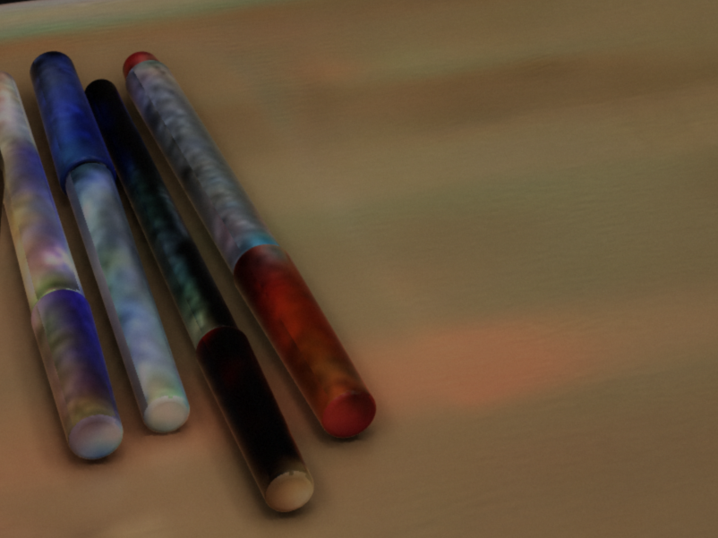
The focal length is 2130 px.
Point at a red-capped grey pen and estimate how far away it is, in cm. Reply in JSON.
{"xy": [147, 94], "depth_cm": 50.3}
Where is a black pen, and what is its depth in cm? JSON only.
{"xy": [219, 328], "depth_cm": 42.1}
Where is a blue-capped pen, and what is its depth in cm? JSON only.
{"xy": [108, 260], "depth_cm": 44.3}
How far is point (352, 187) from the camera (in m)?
0.487
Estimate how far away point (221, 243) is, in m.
0.453
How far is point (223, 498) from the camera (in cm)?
39.4
